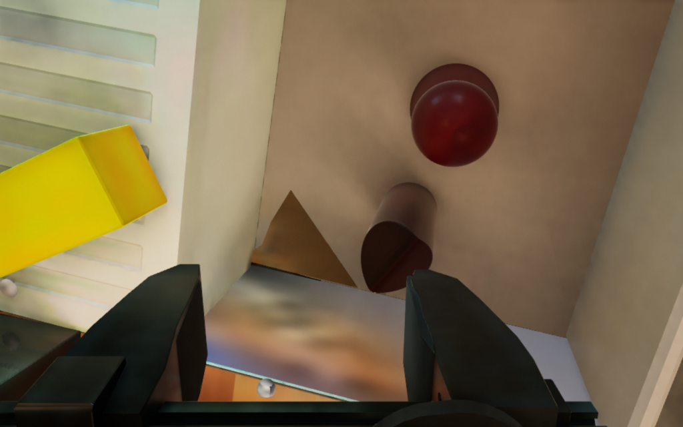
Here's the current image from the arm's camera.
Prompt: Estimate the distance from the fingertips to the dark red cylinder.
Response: Approx. 7.6 cm.

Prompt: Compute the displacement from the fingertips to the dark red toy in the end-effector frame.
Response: 4.8 cm to the right, 3.1 cm up, 7.1 cm forward.

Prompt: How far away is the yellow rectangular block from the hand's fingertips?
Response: Approx. 9.5 cm.

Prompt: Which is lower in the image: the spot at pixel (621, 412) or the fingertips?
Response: The spot at pixel (621, 412).

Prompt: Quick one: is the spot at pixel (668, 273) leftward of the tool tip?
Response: No.

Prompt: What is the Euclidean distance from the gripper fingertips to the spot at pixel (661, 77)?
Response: Approx. 18.3 cm.

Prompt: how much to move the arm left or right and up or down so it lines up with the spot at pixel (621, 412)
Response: 10.5 cm to the right, 6.2 cm down.

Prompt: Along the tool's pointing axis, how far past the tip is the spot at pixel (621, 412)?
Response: Approx. 4.7 cm.

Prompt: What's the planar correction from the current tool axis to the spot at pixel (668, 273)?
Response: 11.4 cm to the right, 1.1 cm down.

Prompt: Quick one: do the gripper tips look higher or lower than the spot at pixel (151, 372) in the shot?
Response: Higher.

